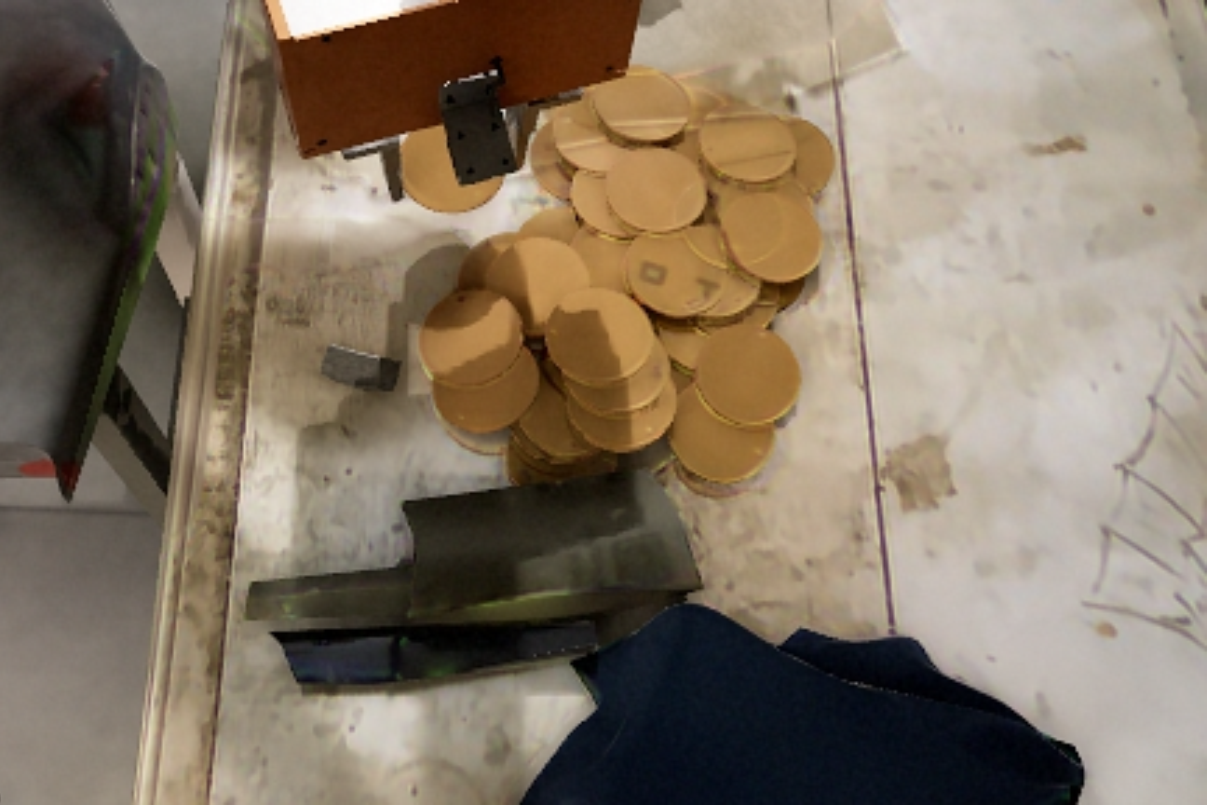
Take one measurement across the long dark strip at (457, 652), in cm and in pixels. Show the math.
Physical size ≈ 14.8 cm
Opposite edges: (285, 658), (594, 649)
Size in the image = √((594 - 285)² + (658 - 649)²) = 309 px
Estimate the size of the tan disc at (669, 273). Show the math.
Physical size ≈ 5.7 cm
Opposite edges: (626, 279), (729, 267)
Size in the image = √((729 - 626)² + (279 - 267)²) = 104 px
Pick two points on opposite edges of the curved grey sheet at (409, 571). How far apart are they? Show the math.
Physical size ≈ 21.8 cm
Opposite edges: (248, 594), (686, 534)
Size in the image = √((686 - 248)² + (594 - 534)²) = 442 px
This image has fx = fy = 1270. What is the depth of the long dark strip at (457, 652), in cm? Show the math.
Depth = focal length × physical size / size in the image = 1270 × 14.8 / 309 = 60.8 cm
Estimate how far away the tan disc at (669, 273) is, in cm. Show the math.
Depth = focal length × physical size / size in the image = 1270 × 5.7 / 104 = 69.6 cm
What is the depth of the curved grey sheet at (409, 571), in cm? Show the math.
Depth = focal length × physical size / size in the image = 1270 × 21.8 / 442 = 62.6 cm
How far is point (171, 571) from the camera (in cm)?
63.1
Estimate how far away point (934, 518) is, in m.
0.649
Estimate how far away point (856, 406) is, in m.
0.671
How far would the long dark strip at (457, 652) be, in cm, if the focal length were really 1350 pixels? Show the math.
Depth = focal length × physical size / size in the image = 1350 × 14.8 / 309 = 64.7 cm
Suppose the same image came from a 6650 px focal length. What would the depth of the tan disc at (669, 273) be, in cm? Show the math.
Depth = focal length × physical size / size in the image = 6650 × 5.7 / 104 = 364.5 cm
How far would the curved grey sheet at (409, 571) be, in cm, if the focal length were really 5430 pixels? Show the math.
Depth = focal length × physical size / size in the image = 5430 × 21.8 / 442 = 267.8 cm
